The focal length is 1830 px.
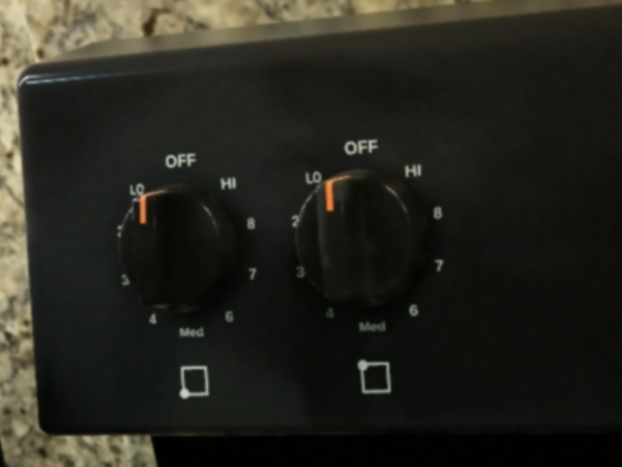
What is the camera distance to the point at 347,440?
0.739 m

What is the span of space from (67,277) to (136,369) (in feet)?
0.151

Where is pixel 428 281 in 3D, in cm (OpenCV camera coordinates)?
(4.1, 1.7, 64.3)

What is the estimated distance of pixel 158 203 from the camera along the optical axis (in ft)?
2.155

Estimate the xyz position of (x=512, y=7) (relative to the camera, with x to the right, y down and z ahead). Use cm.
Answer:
(7.2, -8.1, 65.3)

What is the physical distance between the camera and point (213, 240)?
66.4 cm

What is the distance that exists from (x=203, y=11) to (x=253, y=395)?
174 mm

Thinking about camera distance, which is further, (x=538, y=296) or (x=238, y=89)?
(x=238, y=89)

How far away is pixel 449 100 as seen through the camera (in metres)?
0.637

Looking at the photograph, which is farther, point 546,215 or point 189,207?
point 189,207

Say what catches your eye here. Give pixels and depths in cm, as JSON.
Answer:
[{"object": "stove knob", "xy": [184, 252], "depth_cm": 66.8}]

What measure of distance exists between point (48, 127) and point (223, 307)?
0.101 m

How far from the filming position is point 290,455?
29.60 inches

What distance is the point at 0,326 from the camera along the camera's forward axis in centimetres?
85.1

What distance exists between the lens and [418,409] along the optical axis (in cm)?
64.6

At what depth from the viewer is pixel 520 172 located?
627 mm

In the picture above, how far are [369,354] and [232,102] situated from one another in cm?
10.6
